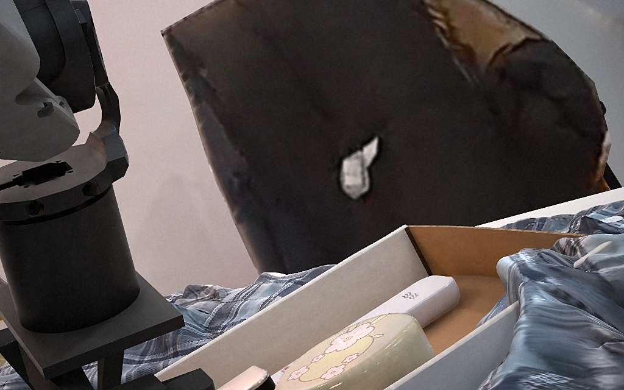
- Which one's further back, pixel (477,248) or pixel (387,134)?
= pixel (387,134)
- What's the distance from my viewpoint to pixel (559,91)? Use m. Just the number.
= 2.11
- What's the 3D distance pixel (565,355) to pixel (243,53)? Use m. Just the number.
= 1.75
